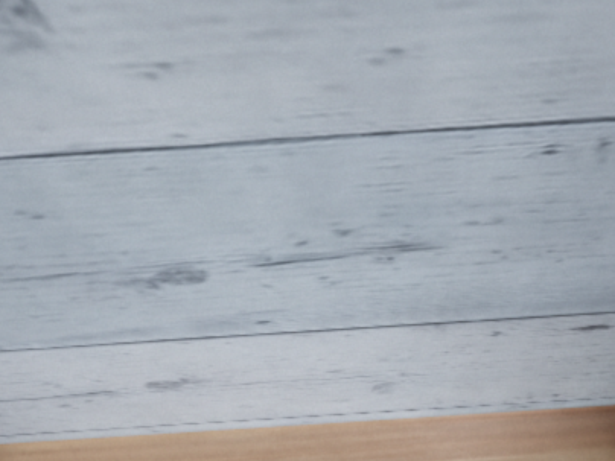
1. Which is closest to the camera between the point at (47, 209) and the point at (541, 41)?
The point at (541, 41) is closer to the camera.
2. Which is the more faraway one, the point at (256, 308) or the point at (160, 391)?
The point at (160, 391) is more distant.
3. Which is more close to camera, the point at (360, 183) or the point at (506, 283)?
the point at (360, 183)
